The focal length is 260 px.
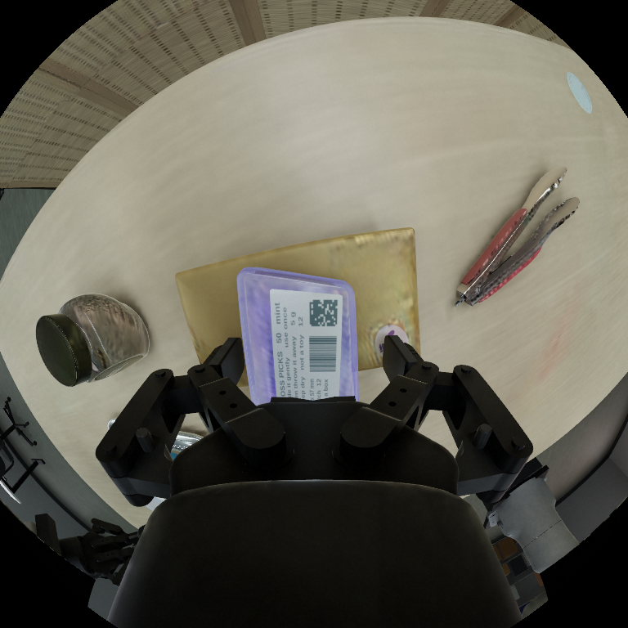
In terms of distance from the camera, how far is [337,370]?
0.451 ft

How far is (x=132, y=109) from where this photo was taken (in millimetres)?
539

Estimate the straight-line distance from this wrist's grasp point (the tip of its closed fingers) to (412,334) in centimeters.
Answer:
6.8

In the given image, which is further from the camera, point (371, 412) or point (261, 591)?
point (371, 412)

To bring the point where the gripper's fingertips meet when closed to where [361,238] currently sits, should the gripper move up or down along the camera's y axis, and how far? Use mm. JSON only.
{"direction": "up", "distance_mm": 65}

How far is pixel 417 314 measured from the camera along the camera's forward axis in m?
0.16

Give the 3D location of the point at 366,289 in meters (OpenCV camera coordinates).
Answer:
(0.032, -0.015, 0.153)

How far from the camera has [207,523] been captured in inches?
0.87

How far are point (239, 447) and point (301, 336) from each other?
7.6cm

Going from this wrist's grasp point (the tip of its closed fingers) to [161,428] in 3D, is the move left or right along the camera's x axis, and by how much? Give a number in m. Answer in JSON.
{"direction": "left", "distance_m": 0.059}

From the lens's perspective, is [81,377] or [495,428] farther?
[81,377]

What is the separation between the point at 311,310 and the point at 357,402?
0.182 feet

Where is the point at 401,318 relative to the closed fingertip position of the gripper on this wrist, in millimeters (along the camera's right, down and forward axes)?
(58, -18, 3)

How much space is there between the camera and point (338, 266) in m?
0.15

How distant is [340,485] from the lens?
28 millimetres

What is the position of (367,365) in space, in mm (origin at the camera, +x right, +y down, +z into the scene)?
(36, 35, 169)

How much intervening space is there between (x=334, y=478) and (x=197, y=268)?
14.2 cm

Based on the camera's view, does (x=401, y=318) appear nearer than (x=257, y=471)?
No

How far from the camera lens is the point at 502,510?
0.35m

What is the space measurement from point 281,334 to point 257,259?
4.9cm

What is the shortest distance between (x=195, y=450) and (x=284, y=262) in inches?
4.42

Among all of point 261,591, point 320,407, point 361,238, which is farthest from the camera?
point 361,238

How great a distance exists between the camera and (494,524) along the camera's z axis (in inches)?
15.83

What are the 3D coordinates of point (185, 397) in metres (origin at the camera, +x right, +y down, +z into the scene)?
(-0.057, 0.037, 0.099)

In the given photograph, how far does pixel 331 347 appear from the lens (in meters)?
0.13

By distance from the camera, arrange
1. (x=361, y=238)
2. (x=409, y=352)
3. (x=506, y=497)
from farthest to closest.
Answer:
(x=506, y=497)
(x=361, y=238)
(x=409, y=352)

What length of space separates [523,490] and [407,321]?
1.960 ft
